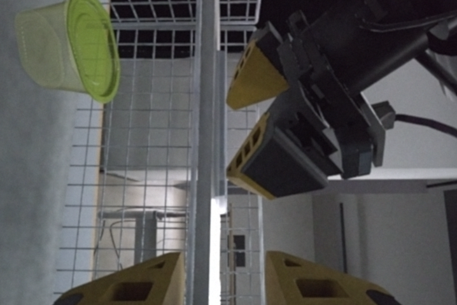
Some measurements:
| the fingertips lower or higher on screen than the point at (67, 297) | higher |
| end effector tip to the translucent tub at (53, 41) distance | 261mm |
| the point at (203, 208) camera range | 169mm |
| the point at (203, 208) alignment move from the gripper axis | left: 13mm / down: 28mm |
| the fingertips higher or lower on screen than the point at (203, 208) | lower |
